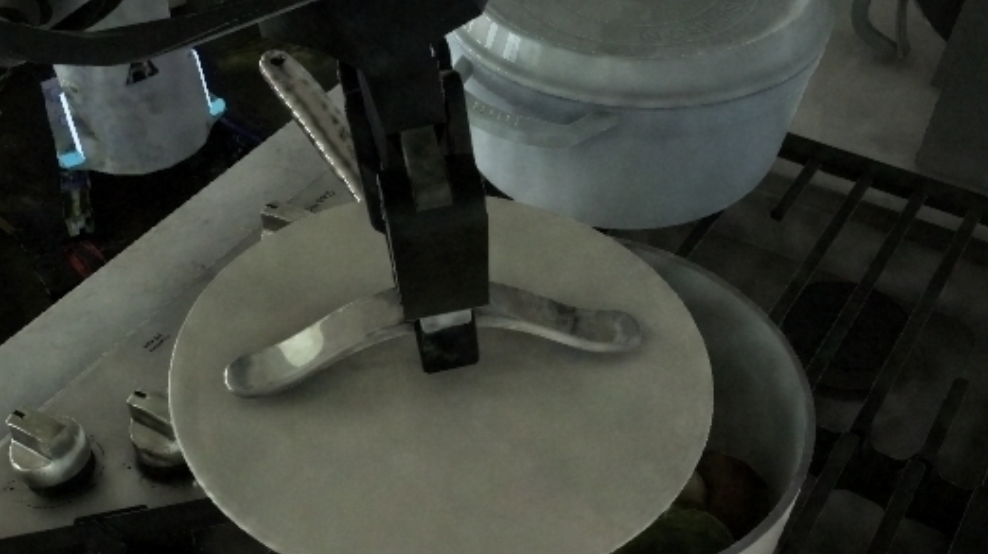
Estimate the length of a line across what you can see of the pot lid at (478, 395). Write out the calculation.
True size ≈ 19.8 cm
Endpoints: (168, 395), (713, 395)
Size in the image = 713 - 168 = 545 px
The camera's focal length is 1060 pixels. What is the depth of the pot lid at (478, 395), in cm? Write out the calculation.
Depth = focal length × true size / size in the image = 1060 × 19.8 / 545 = 38.5 cm
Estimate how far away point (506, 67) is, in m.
0.611
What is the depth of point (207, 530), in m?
0.585
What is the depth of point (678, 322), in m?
0.407
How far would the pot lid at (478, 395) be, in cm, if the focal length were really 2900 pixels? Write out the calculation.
Depth = focal length × true size / size in the image = 2900 × 19.8 / 545 = 105.4 cm
